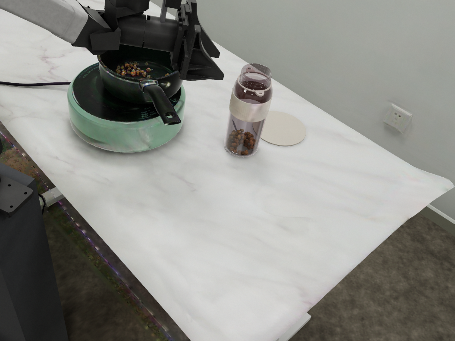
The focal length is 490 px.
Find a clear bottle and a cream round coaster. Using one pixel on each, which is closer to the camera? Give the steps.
Clear bottle: pixel (258, 84), depth ≈ 93.3 cm
Cream round coaster: pixel (275, 128), depth ≈ 113.8 cm
Compare the depths: 93.3 < 113.8
Answer: clear bottle
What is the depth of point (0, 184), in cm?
94.5
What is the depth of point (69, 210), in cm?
186.5
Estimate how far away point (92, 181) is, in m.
0.99
